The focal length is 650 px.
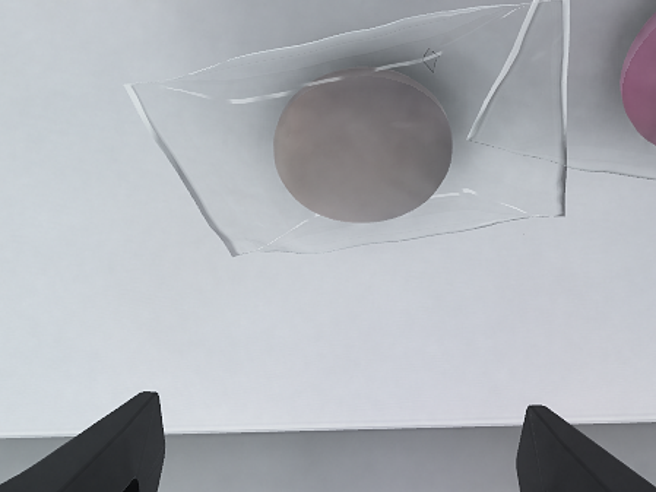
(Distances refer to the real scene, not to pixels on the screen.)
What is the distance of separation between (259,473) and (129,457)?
0.684 feet

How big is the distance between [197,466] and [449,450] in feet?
0.377

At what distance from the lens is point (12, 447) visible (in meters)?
0.314

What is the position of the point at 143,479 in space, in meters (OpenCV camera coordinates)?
(-0.030, 0.038, 0.105)

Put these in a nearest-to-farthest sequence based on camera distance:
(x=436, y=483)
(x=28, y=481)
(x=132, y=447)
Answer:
(x=28, y=481) → (x=132, y=447) → (x=436, y=483)

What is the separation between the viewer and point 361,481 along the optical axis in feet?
0.937

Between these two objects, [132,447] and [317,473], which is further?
[317,473]

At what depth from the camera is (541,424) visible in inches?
4.05

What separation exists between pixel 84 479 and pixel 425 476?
22.7 cm

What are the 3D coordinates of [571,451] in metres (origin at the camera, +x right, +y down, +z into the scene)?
(0.034, 0.029, 0.090)

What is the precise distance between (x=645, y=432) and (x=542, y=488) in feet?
0.713

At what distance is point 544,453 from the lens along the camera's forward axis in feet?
0.331

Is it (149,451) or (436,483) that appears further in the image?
(436,483)

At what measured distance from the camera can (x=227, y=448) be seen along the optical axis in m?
0.301

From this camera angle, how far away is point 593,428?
0.948ft

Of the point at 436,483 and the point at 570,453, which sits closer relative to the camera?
the point at 570,453

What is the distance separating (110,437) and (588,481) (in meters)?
0.065

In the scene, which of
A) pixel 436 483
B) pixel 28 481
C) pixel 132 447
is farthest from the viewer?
pixel 436 483

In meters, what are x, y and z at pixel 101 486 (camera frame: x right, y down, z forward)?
(-0.030, 0.032, 0.087)

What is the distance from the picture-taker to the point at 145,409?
104 mm

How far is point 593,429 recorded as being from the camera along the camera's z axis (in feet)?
0.947

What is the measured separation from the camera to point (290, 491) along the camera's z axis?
28.6 cm

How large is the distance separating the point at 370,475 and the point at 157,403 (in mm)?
197
